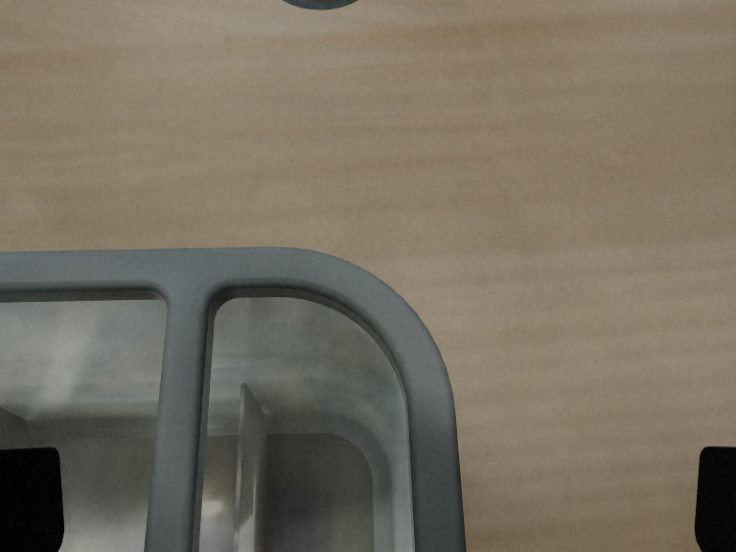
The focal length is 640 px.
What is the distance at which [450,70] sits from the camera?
0.814 feet

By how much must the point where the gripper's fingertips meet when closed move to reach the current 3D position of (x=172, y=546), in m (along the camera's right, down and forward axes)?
(-0.026, 0.002, -0.014)

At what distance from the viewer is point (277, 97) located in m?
0.242

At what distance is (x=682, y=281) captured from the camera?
0.708 feet

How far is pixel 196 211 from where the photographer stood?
224mm

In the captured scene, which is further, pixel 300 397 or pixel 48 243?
pixel 48 243

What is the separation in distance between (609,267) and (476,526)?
0.096m

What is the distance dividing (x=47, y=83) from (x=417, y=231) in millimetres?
151

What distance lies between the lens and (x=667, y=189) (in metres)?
0.229

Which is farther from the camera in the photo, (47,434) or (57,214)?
(57,214)

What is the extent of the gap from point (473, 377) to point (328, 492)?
5.7cm

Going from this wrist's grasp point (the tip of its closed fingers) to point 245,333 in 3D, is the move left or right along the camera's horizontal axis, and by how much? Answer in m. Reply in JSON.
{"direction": "left", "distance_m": 0.025}

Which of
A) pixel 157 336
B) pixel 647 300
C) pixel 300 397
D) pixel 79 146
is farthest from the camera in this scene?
pixel 79 146

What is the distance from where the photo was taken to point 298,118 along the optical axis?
23.9cm

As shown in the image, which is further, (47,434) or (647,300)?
(647,300)

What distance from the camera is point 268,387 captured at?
0.531 feet

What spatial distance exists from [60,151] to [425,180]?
0.432ft

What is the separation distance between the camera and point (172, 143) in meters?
0.234

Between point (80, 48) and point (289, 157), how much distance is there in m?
0.097

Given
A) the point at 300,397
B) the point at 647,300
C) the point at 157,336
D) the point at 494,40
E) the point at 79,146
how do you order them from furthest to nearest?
the point at 494,40, the point at 79,146, the point at 647,300, the point at 300,397, the point at 157,336

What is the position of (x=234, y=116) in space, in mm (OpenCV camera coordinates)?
(-50, -59, 239)

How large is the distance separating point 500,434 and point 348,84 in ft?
0.457

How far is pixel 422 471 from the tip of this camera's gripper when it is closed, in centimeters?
1.3

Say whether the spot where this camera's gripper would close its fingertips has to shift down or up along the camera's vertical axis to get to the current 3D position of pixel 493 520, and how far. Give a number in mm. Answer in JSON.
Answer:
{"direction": "down", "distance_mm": 40}

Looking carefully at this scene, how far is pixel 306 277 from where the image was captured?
9.3 cm

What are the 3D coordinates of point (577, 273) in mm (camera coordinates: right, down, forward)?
(70, -1, 216)

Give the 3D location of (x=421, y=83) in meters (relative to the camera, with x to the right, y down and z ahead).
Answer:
(0.020, -0.073, 0.246)
